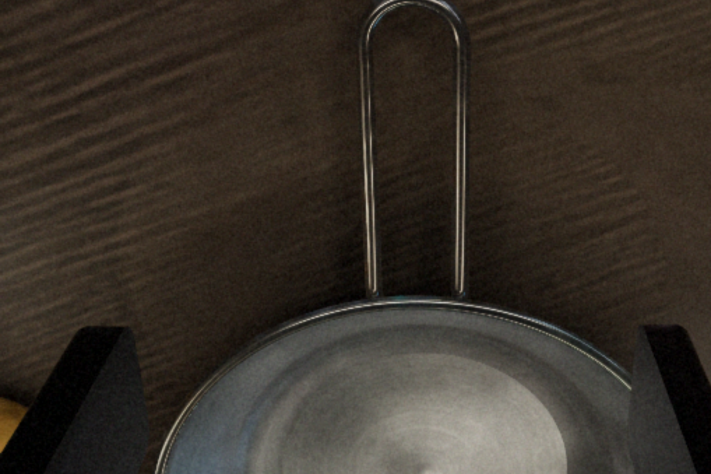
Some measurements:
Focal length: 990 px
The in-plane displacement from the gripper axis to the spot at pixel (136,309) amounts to 69 mm left and 46 mm down.
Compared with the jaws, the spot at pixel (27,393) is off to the left.
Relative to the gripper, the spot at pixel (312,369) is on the left.
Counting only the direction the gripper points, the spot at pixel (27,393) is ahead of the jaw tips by 86 mm.
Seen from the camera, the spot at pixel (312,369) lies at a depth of 258 mm.
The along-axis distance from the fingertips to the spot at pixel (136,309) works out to 86 mm.
